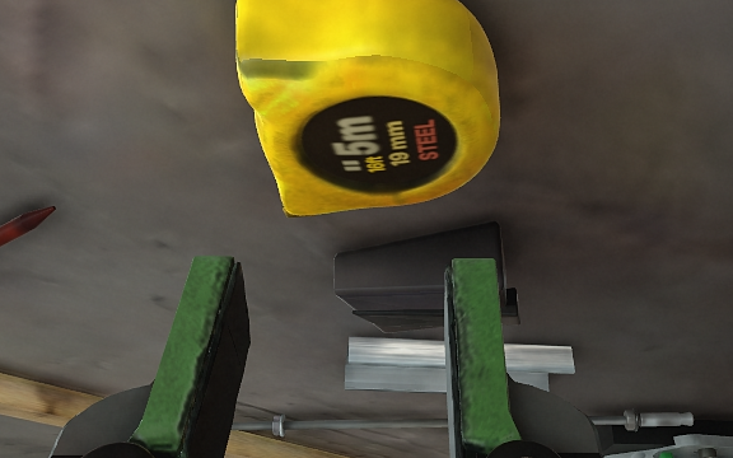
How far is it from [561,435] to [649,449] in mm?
495

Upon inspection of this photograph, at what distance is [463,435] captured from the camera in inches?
3.74

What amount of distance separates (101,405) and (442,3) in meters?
0.122

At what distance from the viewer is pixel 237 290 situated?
0.123 m

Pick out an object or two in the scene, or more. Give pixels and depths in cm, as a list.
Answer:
- yellow tape measure [377,93]: 16.9 cm
- threaded rod [284,425]: 52.4 cm
- short silver profile offcut [393,355]: 38.7 cm
- red pencil [13,232]: 29.0 cm

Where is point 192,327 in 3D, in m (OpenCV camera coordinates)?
(-0.027, 0.015, 0.113)

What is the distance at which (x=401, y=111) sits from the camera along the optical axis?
176 mm

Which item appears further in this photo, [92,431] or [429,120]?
[429,120]

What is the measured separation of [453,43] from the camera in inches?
6.73

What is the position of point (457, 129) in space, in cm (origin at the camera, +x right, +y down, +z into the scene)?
(2.3, -2.6, 18.3)

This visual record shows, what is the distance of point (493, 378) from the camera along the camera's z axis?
0.336 feet

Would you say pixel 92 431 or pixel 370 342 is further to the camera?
pixel 370 342

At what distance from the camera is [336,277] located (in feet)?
0.992

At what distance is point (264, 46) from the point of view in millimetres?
168

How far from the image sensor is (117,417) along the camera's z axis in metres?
0.104

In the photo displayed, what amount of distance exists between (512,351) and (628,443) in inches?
7.53

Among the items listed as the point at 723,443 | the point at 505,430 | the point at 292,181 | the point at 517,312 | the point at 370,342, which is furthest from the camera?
the point at 723,443

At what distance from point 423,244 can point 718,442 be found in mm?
360
